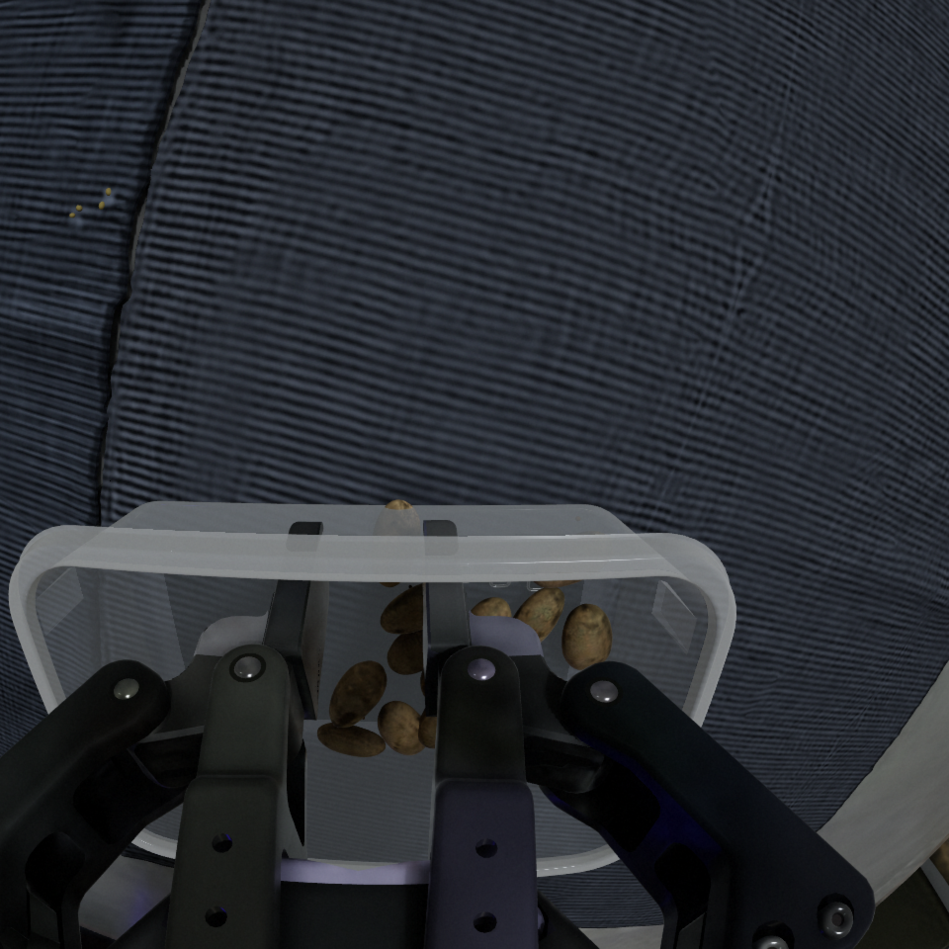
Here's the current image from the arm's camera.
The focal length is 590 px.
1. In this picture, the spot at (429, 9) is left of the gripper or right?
Right.
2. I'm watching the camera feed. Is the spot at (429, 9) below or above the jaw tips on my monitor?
In the image, the spot at (429, 9) is above the jaw tips.
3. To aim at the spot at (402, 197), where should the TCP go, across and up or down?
Approximately 0.2 in to the right and 2.9 in up.
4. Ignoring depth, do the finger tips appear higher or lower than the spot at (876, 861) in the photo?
In the photo, the finger tips appear higher than the spot at (876, 861).
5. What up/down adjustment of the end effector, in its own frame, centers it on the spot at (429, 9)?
Shift 4.7 in up to line up.
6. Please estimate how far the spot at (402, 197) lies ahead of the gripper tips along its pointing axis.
Roughly 1.4 in ahead of the tips.
